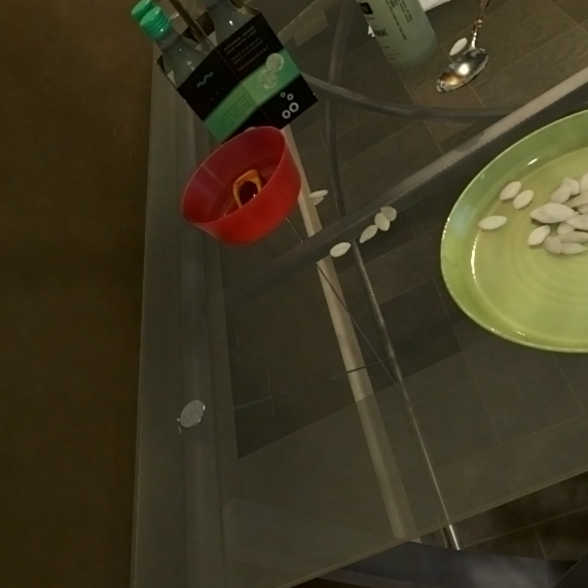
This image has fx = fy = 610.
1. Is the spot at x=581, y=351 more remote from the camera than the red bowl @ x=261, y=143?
no
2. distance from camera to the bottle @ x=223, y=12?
about 59.5 centimeters
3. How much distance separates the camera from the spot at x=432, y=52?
about 58.4 centimeters
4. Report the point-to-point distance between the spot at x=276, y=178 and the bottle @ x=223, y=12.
about 18.9 centimeters
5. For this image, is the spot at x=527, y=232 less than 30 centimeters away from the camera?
no
